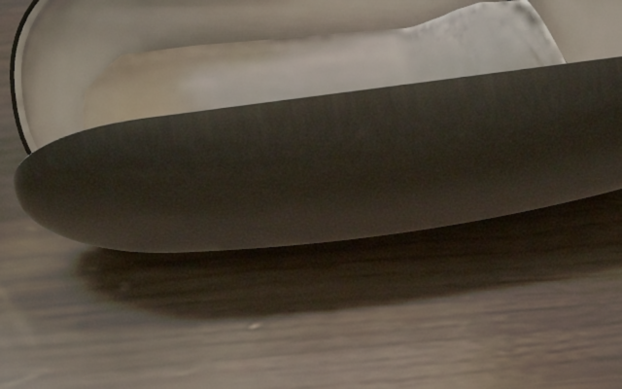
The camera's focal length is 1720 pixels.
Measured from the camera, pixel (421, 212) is 372 mm away.
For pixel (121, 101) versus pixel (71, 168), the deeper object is pixel (121, 101).
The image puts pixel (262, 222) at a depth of 365 mm.
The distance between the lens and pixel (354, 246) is 396 mm.
